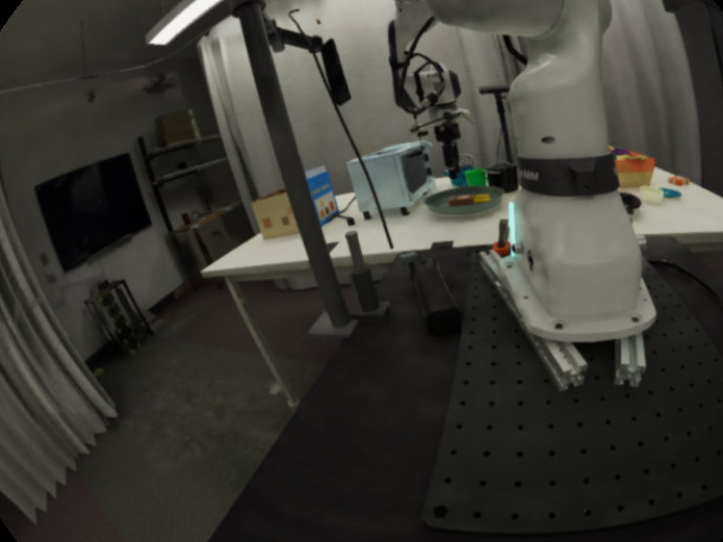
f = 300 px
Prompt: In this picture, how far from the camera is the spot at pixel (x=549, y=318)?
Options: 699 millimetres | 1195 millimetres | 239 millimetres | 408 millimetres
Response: 239 millimetres

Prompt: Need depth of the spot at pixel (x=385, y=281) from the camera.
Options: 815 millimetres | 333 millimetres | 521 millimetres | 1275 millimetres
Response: 521 millimetres

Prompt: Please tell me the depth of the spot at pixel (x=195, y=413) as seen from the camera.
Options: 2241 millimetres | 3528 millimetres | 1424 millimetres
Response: 1424 millimetres

